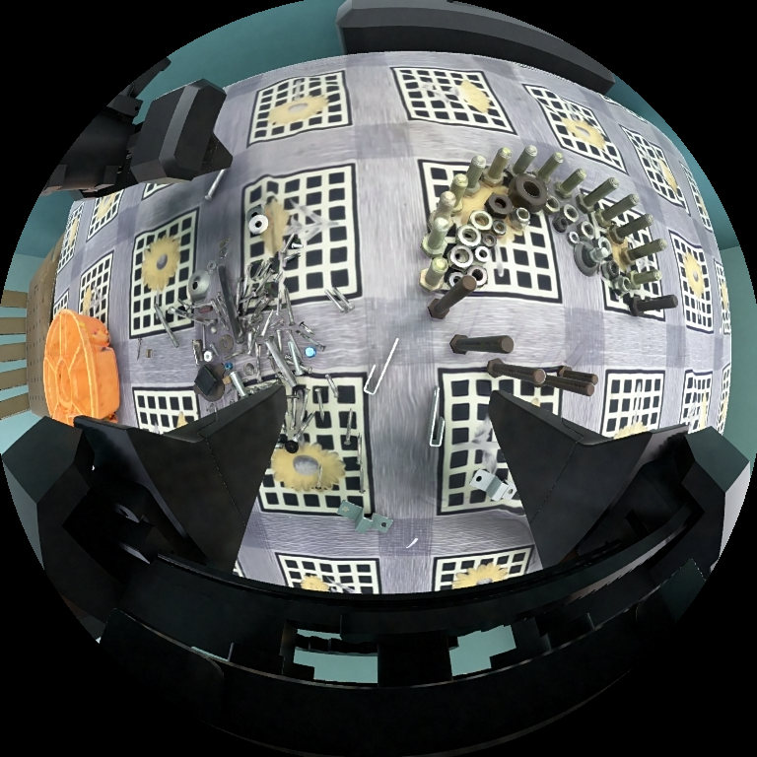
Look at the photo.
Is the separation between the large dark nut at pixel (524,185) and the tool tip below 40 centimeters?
yes
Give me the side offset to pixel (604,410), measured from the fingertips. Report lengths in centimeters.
21.8 centimeters right, more or less.
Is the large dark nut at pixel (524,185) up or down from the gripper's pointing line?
Move the gripper up.
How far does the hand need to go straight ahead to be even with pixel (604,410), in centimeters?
6.5 centimeters along the approach axis.
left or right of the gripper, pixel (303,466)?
For pixel (303,466), it's left.
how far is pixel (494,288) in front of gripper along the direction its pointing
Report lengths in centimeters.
Looks like 10.7 centimeters.
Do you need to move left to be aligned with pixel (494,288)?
no
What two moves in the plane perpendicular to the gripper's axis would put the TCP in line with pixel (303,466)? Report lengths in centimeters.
Shift 6.9 centimeters left and 10.5 centimeters down.
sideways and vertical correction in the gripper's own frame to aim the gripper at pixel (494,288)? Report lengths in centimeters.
Move 8.9 centimeters right and 3.9 centimeters up.
